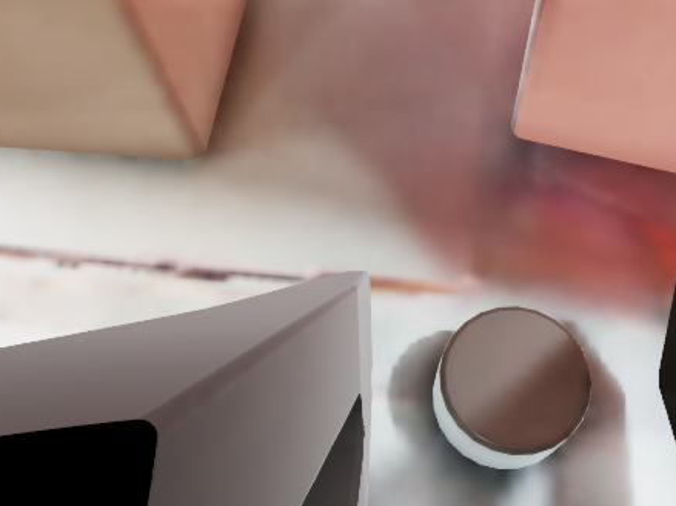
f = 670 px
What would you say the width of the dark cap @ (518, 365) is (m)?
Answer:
Roughly 0.019 m.
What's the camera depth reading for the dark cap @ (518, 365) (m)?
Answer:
Around 0.074 m.
